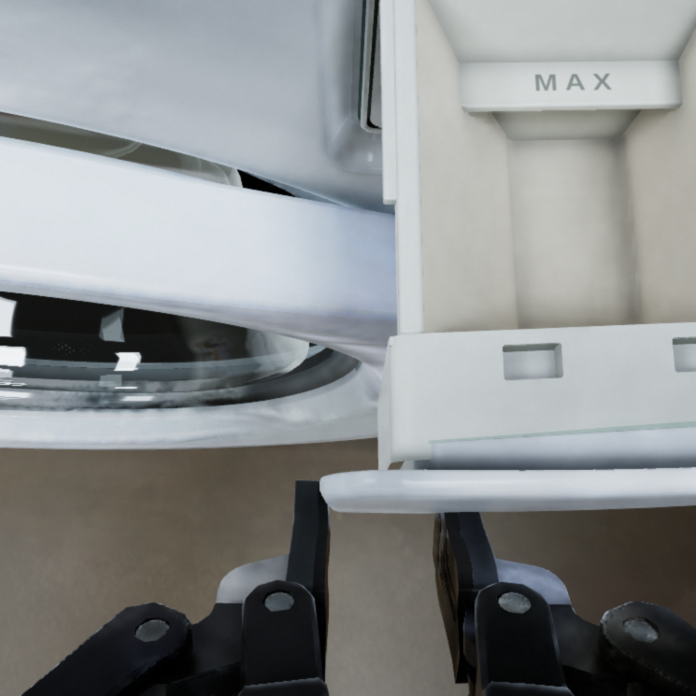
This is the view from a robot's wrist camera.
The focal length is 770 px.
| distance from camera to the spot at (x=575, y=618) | 13 cm. |
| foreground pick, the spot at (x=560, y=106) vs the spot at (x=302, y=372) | The spot at (x=560, y=106). |
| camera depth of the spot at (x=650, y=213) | 17 cm. |
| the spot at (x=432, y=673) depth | 92 cm. |
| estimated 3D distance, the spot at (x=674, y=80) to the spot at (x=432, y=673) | 88 cm. |
